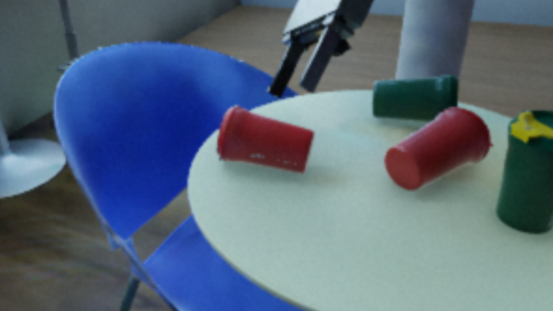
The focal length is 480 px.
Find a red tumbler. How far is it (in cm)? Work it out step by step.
Location: (250, 141)
Edge pixels: (227, 132), (310, 153)
Span in pixels = √((310 − 227)² + (153 − 132)²) = 86 px
Physical span ≈ 12.5 cm
Depth = focal length × physical span / span in pixels = 480 × 12.5 / 86 = 69.8 cm
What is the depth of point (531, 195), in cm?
55.9
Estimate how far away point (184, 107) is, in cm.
109.7
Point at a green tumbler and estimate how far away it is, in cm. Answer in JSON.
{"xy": [535, 208], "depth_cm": 56.5}
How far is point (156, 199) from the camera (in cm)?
105.8
